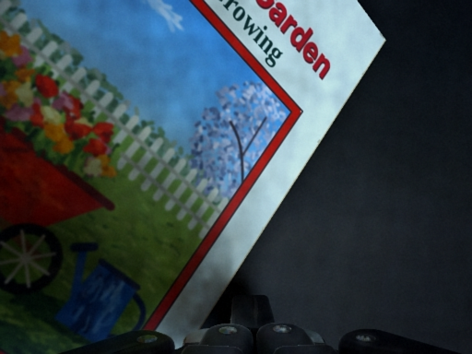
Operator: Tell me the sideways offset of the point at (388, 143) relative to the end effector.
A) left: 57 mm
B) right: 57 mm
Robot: B)
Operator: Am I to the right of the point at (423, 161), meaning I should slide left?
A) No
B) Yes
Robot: A)
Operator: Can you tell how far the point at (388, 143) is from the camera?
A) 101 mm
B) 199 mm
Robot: B)
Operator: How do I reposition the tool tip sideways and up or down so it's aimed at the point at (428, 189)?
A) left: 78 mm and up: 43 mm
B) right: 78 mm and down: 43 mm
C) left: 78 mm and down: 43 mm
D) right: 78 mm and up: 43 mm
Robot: D)
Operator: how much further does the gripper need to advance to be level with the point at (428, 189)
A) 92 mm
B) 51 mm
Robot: B)
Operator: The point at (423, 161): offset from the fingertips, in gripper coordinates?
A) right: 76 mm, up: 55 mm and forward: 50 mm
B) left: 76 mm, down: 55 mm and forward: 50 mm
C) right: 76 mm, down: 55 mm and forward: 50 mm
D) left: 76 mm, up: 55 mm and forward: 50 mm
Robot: A)
